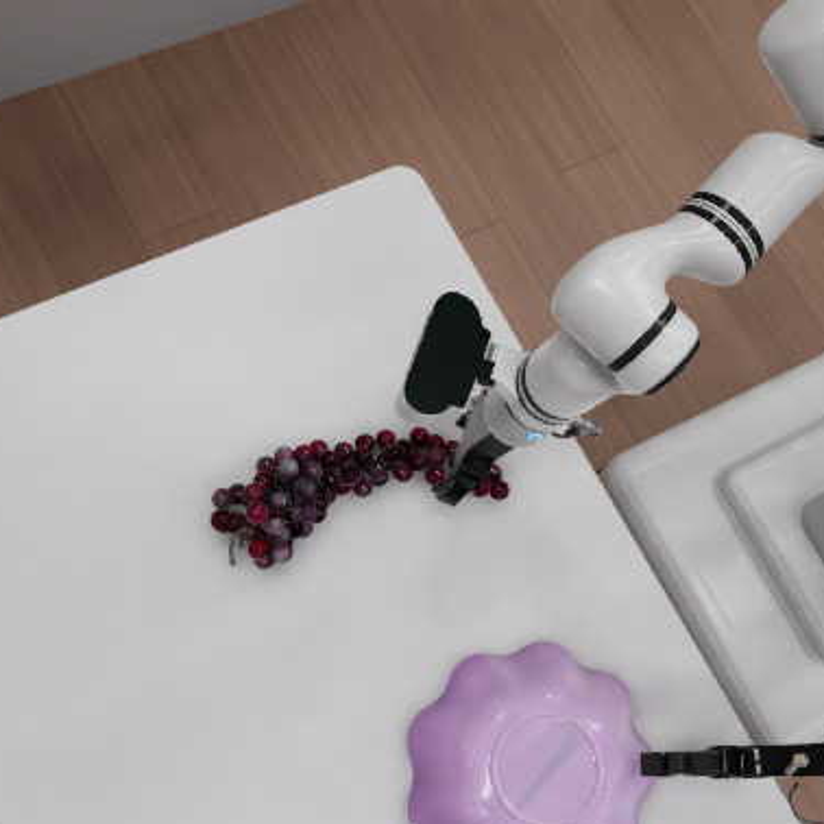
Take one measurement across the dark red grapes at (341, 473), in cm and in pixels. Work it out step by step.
Real span ≈ 19.7 cm
Edge pixels: (228, 533), (426, 429)
Span in the image = √((426 − 228)² + (533 − 429)²) = 224 px
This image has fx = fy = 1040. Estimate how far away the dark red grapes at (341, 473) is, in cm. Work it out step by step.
Distance from the camera = focal length × real span ÷ span in the image = 1040 × 19.7 ÷ 224 = 91.5 cm
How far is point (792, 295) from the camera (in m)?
1.98
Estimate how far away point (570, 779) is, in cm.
85.0
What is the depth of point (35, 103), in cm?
181.0
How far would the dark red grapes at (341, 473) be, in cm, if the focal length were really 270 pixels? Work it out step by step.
Distance from the camera = focal length × real span ÷ span in the image = 270 × 19.7 ÷ 224 = 23.7 cm
